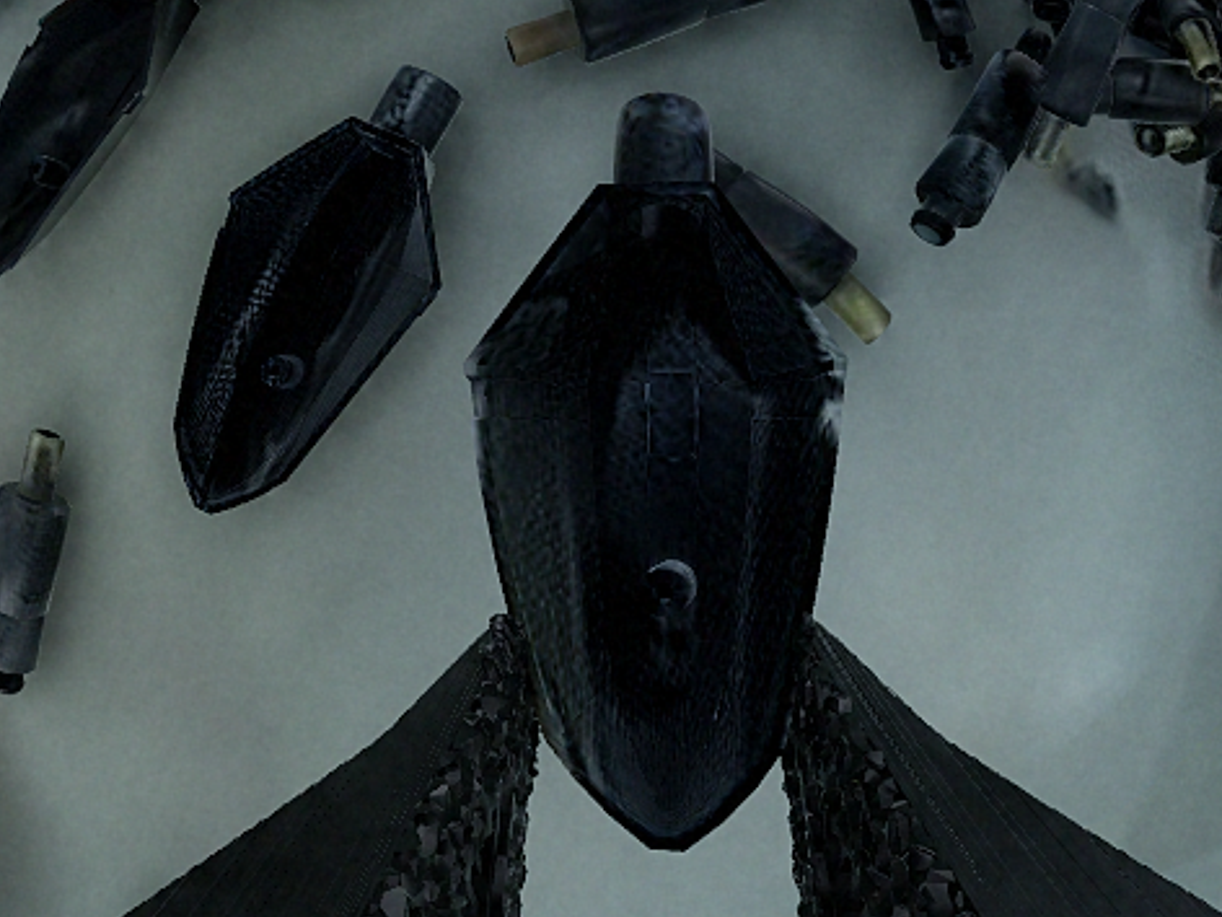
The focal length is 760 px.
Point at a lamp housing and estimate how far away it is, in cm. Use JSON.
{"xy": [640, 490], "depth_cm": 11.1}
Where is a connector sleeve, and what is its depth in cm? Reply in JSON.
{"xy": [24, 509], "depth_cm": 12.1}
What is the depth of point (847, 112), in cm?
17.1
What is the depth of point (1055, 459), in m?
0.18
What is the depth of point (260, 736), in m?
0.15
